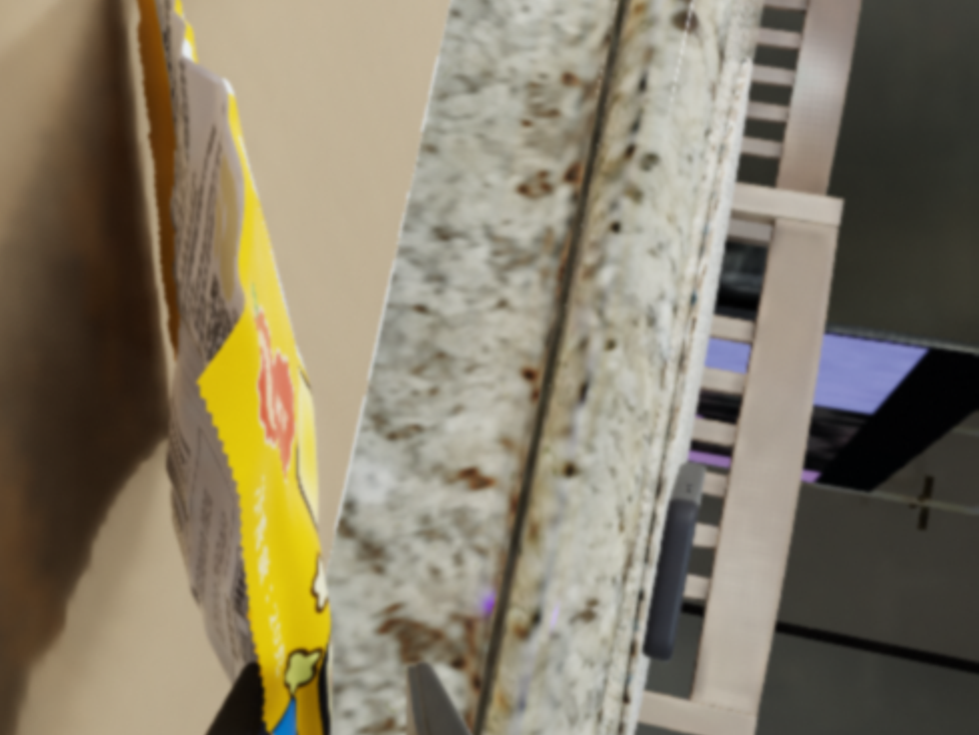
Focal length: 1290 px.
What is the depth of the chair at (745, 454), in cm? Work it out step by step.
Physical span ≈ 46.0 cm
Edge pixels: (694, 734), (793, 192)
Apparent span = √((793 - 694)² + (734 - 192)²) = 551 px
Distance from the camera = focal length × physical span / apparent span = 1290 × 46.0 / 551 = 107.7 cm
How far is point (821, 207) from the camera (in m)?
1.095
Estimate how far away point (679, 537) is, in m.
0.559
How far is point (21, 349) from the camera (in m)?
0.186
